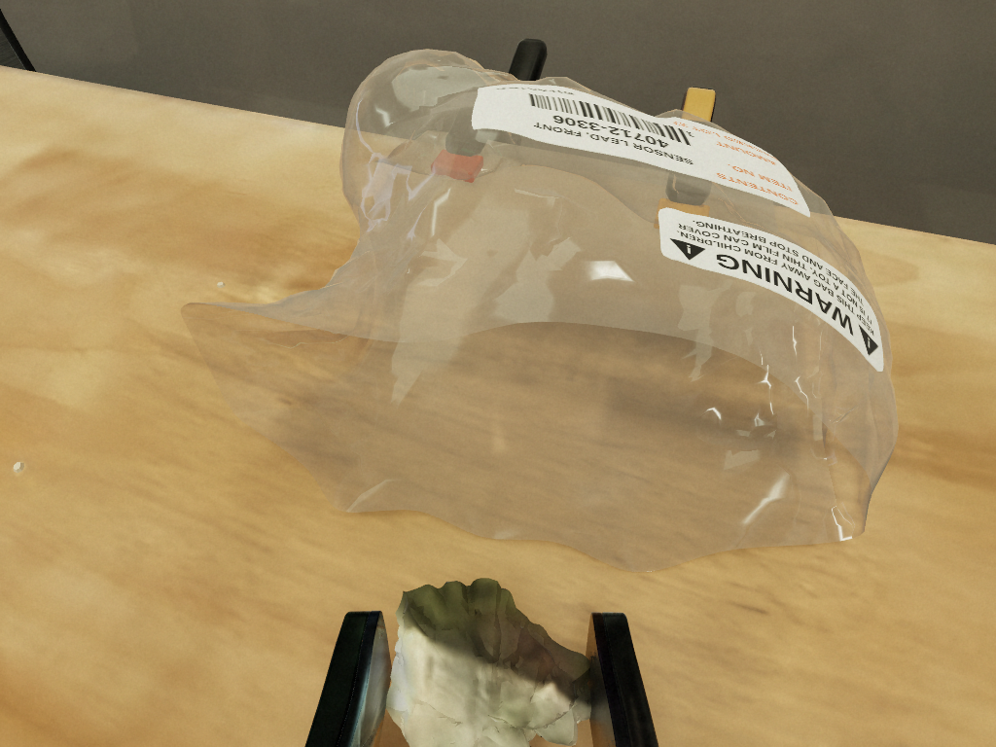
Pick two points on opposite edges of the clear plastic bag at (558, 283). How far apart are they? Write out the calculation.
Real size ≈ 15.1 cm
Endpoints: (501, 538), (602, 95)
Apparent size = √((602 - 501)² + (538 - 95)²) = 454 px
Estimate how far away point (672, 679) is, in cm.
16.0
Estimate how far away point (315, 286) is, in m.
0.263
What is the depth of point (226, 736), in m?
0.153
